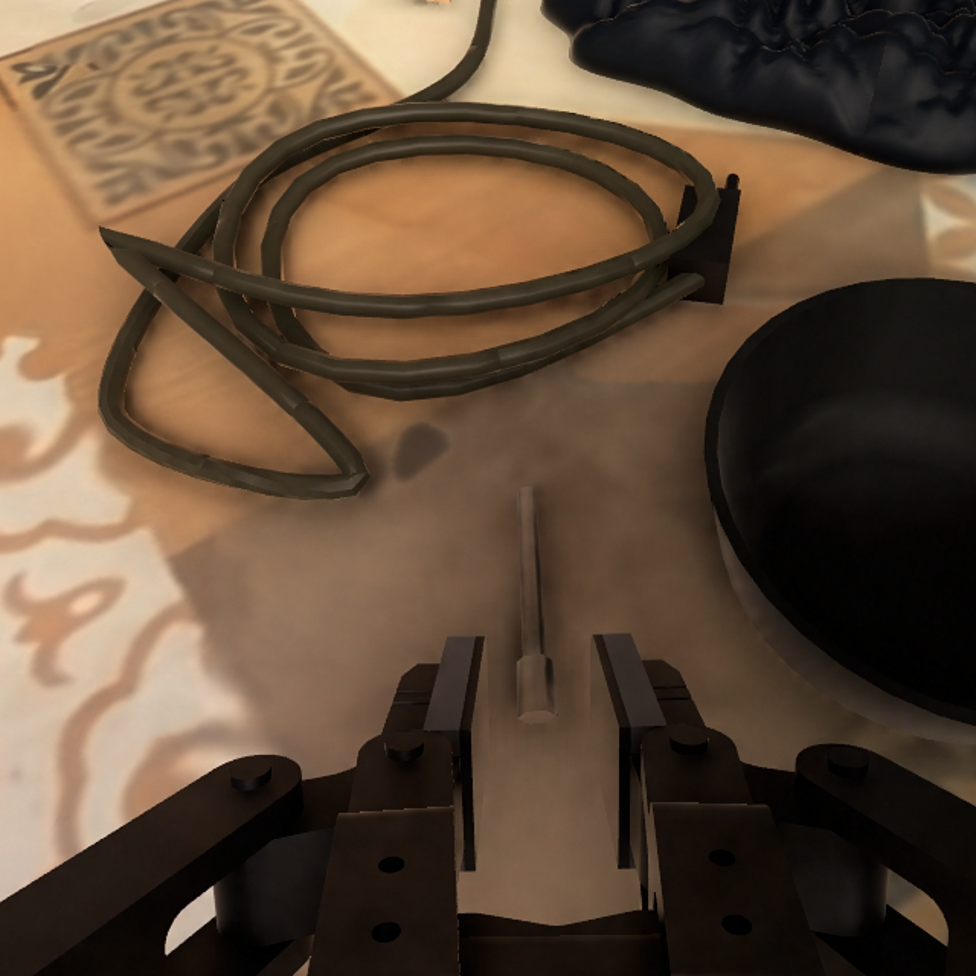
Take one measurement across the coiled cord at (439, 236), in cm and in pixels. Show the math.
Physical size ≈ 17.5 cm
Edge pixels: (99, 414), (642, 131)
Size in pixels = sqrt((642 - 99)^2 + (414 - 131)^2) = 612 px
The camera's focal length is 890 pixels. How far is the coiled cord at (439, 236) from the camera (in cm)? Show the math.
Distance from the camera = focal length * physical size / size in pixels = 890 * 17.5 / 612 = 25.4 cm
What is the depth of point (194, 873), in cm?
9.3
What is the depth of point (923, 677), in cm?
18.4
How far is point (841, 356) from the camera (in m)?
0.201
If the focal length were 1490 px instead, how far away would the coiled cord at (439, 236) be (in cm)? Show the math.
Distance from the camera = focal length * physical size / size in pixels = 1490 * 17.5 / 612 = 42.6 cm
